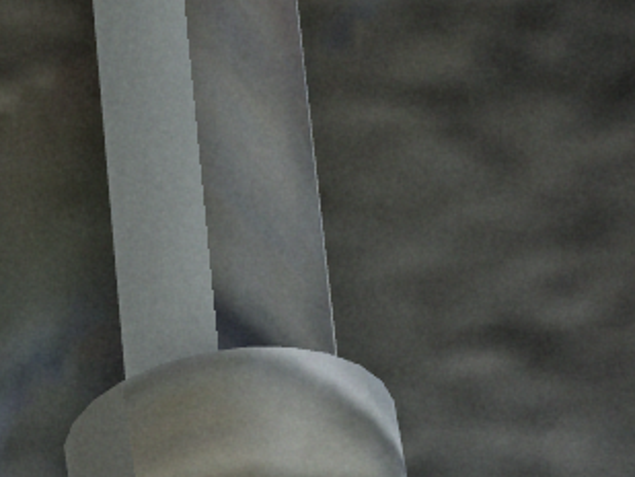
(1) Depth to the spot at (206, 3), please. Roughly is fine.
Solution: 23 inches
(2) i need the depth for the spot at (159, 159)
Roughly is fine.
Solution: 23 inches
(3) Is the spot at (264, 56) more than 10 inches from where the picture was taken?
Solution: Yep
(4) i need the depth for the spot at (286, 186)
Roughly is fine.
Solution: 23 inches
